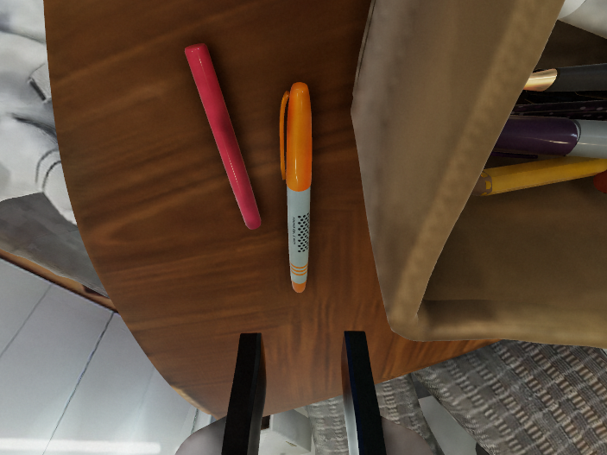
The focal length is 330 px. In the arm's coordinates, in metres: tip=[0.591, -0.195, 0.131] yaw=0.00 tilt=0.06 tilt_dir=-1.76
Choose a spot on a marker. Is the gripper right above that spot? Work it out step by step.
Marker: pixel (297, 234)
Where the gripper would land: (305, 208)
Offset right in the image: about -0.004 m
Offset up in the image: about -0.018 m
Image right, in the arm's axes = (cos(yaw), sin(yaw)) = (cos(0.00), sin(0.00)) = (1.000, 0.000)
Image up, in the arm's axes = (-sin(yaw), cos(yaw)) = (0.000, 1.000)
Move = offset right * image right + offset up * image up = -0.004 * (1.000, 0.000) + (-0.018) * (0.000, 1.000) = (-0.004, -0.018) m
New position = tip + move = (0.591, -0.195) + (-0.004, -0.018) = (0.587, -0.213) m
Length of the move = sqrt((-0.004)^2 + (-0.018)^2) = 0.018 m
Lined up (within 0.02 m)? 0.018 < 0.02, so yes
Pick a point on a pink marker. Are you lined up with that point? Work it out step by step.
Pink marker: pixel (233, 157)
Where the gripper would land: (305, 208)
Offset right in the image: about -0.034 m
Offset up in the image: about 0.029 m
Image right, in the arm's axes = (cos(yaw), sin(yaw)) = (cos(0.00), sin(0.00)) = (1.000, 0.000)
Image up, in the arm's axes = (-sin(yaw), cos(yaw)) = (0.000, 1.000)
Move = offset right * image right + offset up * image up = -0.034 * (1.000, 0.000) + 0.029 * (0.000, 1.000) = (-0.034, 0.029) m
New position = tip + move = (0.591, -0.195) + (-0.034, 0.029) = (0.557, -0.166) m
Length of the move = sqrt((-0.034)^2 + 0.029^2) = 0.045 m
Lined up (within 0.02 m)? 0.045 >= 0.02, so no
